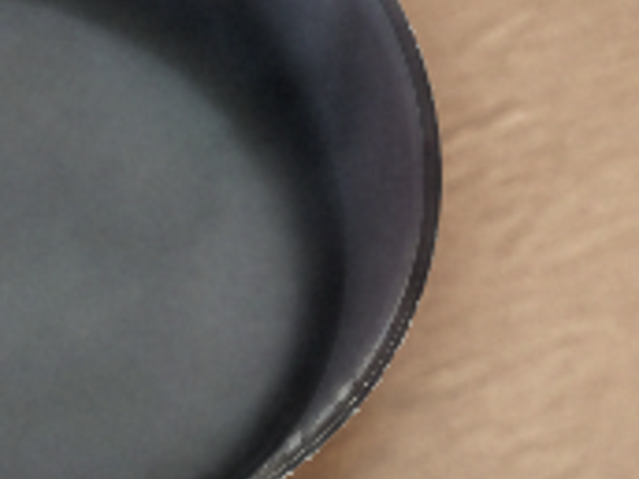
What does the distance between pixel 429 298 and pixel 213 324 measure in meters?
0.023

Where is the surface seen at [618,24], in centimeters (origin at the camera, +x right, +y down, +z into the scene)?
(3.2, -2.3, 64.2)

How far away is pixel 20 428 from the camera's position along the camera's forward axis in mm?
621

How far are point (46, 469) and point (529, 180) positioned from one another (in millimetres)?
61

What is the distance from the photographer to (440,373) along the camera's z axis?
62.9 cm

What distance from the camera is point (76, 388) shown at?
0.623 m

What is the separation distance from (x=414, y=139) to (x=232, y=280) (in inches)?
1.53

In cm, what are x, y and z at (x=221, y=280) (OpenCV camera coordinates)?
(-1.0, 0.4, 62.8)

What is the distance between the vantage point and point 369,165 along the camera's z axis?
0.614m

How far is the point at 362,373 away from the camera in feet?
1.927

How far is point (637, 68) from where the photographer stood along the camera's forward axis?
2.102 ft

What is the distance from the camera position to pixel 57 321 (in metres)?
0.625

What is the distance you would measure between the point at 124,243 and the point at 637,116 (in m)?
0.057

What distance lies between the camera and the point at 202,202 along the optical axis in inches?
24.81
